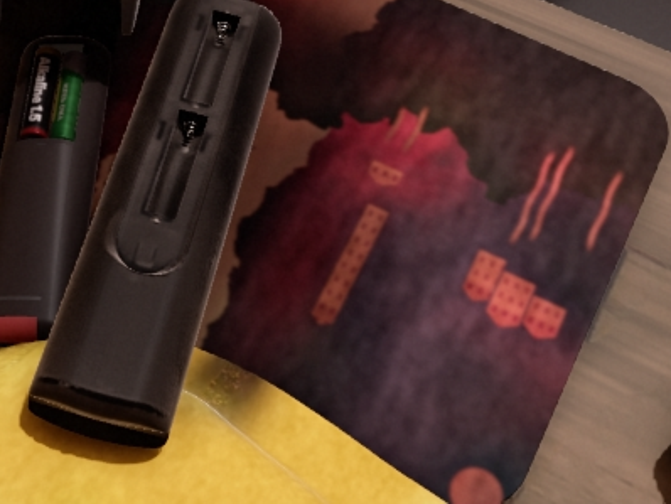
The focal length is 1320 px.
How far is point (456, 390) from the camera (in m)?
0.457
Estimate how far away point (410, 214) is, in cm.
49.3
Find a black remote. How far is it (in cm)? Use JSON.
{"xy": [154, 265], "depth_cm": 43.3}
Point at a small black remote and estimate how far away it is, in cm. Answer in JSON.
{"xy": [37, 257], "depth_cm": 45.1}
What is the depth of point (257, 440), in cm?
43.9
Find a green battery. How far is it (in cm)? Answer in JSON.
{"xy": [66, 123], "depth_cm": 48.6}
